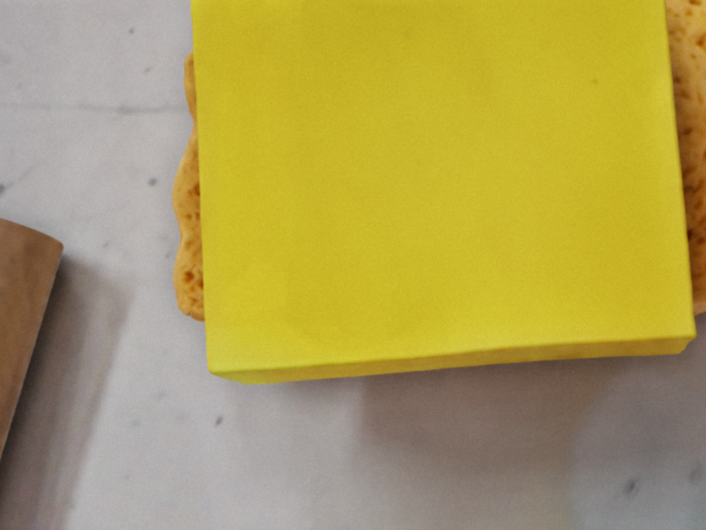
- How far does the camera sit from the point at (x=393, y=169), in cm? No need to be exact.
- ~24 cm
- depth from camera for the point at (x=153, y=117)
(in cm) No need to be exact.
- ~31 cm
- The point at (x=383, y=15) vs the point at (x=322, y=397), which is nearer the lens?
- the point at (x=383, y=15)
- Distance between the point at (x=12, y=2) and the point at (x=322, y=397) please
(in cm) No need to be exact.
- ~12 cm
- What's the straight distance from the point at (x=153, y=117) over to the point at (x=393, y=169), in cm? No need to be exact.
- ~9 cm
